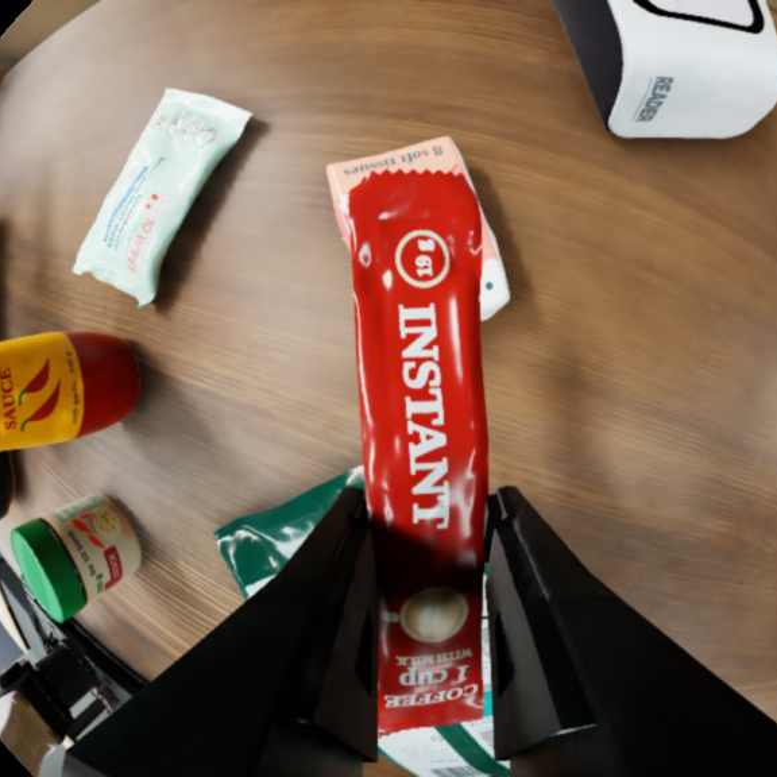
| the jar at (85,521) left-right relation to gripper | left |
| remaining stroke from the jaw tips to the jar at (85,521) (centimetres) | 3.6 |
